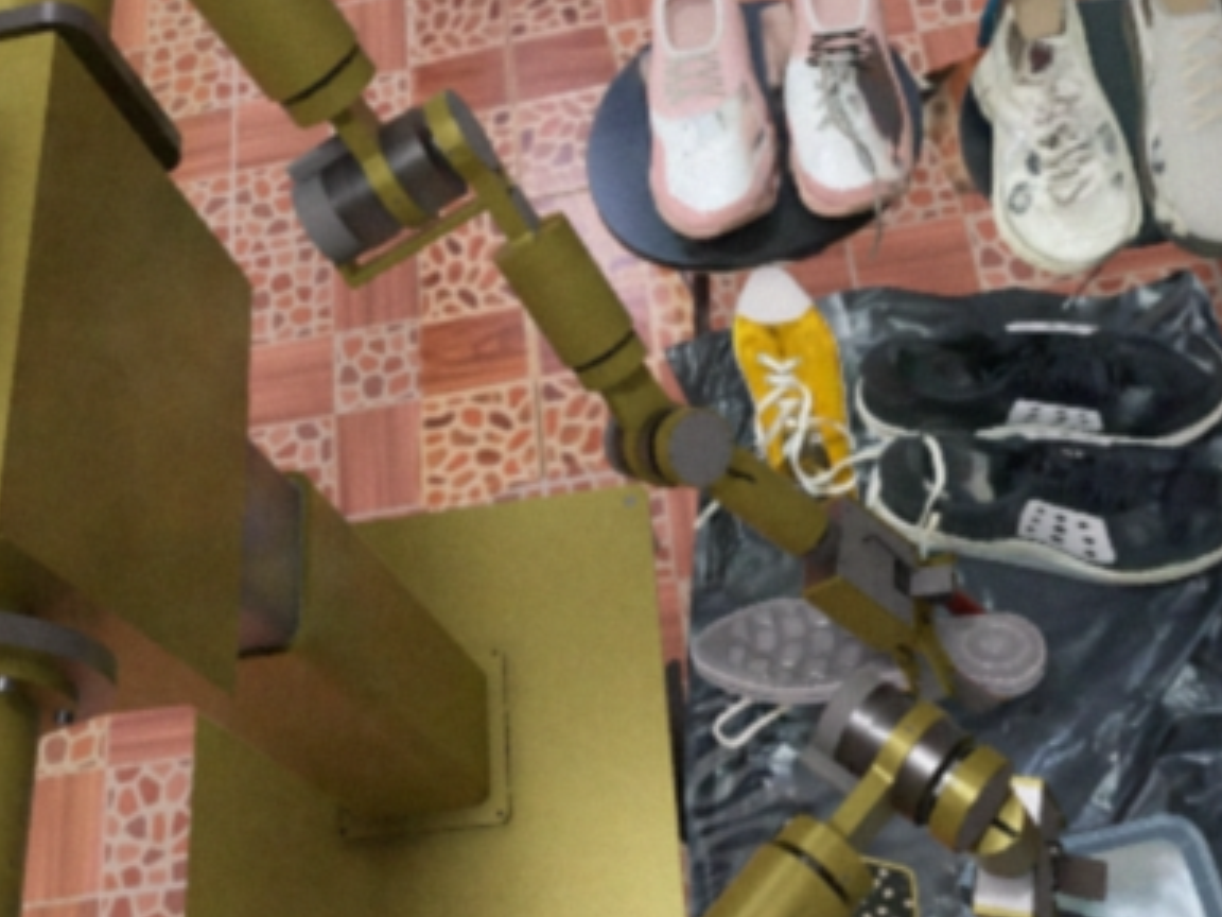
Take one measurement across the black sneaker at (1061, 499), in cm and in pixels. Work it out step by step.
Physical size ≈ 12.0 cm
Edges: (1053, 563), (1071, 433)
Size in the image = √((1071 − 1053)² + (563 − 433)²) = 131 px
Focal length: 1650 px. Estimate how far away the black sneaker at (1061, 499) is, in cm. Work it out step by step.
Depth = focal length × physical size ÷ size in the image = 1650 × 12.0 ÷ 131 = 151.1 cm
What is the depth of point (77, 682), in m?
0.843
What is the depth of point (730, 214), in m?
1.618
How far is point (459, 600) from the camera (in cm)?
173.6
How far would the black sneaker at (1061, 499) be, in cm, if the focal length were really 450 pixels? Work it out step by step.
Depth = focal length × physical size ÷ size in the image = 450 × 12.0 ÷ 131 = 41.2 cm
